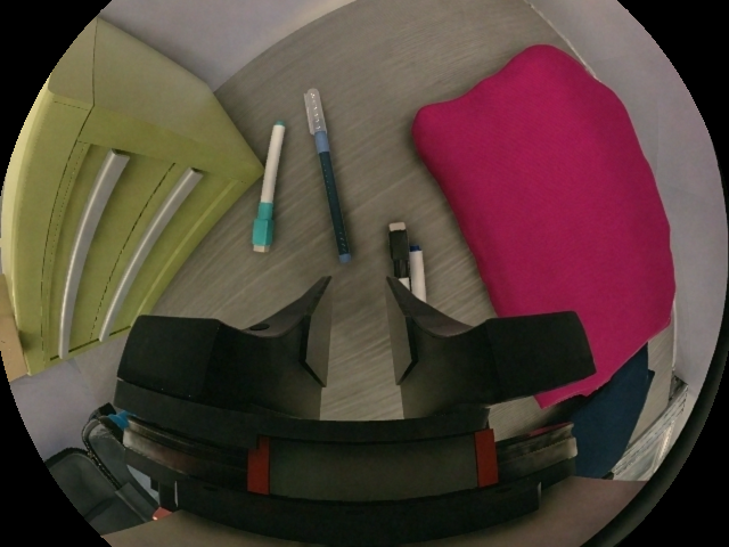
### Please estimate how far the folded magenta cloth at (510,153) lies from the surface at (344,329). Tell me briefly.
Close to 18.4 centimeters.

### Can you tell how far the white pen at (415,260) is from the camera? Answer in a sentence.
The white pen at (415,260) sits about 18.0 centimeters away.

### Report the depth value at the surface at (394,181). Tell me briefly.
18.4 centimeters.

### Depth of the dark blue pen at (341,238) from the viewer? Answer in a sentence.
The camera is 18.6 centimeters from the dark blue pen at (341,238).

